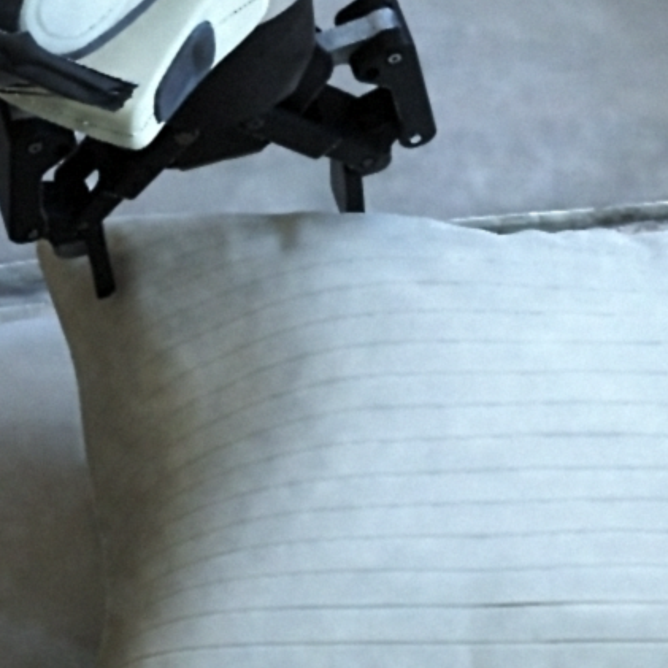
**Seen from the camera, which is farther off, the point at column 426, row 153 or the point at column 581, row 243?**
Farther: the point at column 426, row 153

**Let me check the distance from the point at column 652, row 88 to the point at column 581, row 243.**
Around 257 mm.

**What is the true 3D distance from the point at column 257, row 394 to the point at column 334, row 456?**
Close to 45 mm.

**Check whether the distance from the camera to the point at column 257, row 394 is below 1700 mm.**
yes

